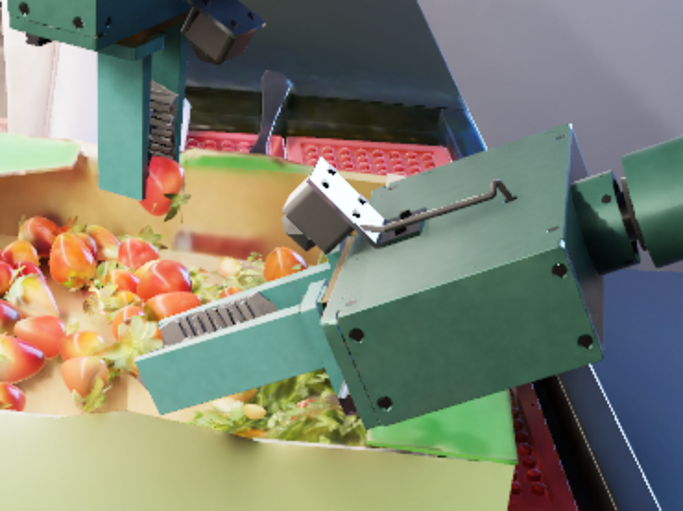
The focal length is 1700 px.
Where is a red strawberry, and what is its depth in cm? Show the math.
Pixel: (161, 176)
Edge pixels: (151, 215), (171, 159)
Size in pixels = sqrt((171 - 151)^2 + (215 - 159)^2) = 59 px
Physical size ≈ 2.9 cm
Depth = focal length * physical size / size in pixels = 1700 * 2.9 / 59 = 83.6 cm
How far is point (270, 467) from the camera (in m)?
0.754
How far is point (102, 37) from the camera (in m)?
0.712
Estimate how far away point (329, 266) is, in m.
0.668
